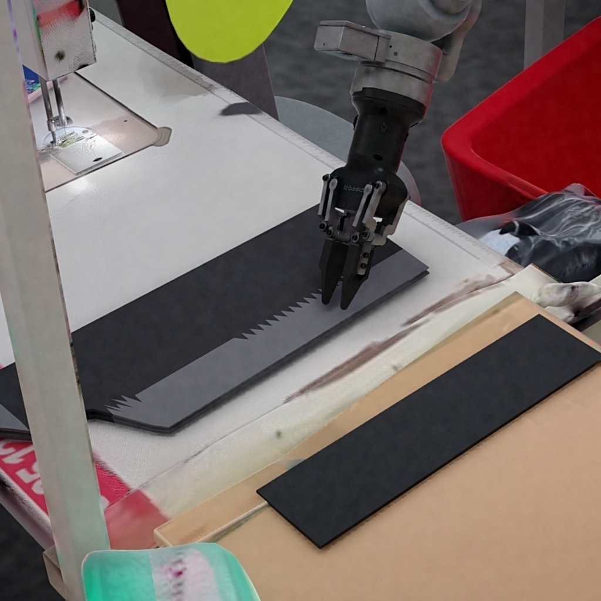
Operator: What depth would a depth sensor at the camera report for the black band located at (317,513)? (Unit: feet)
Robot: The camera is 3.8 feet from the black band located at (317,513).
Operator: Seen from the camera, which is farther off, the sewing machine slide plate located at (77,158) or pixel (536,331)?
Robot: That's the sewing machine slide plate located at (77,158).
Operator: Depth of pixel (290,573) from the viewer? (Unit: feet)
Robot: Estimated at 3.7 feet.
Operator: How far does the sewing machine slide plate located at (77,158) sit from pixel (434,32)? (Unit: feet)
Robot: Roughly 1.6 feet.
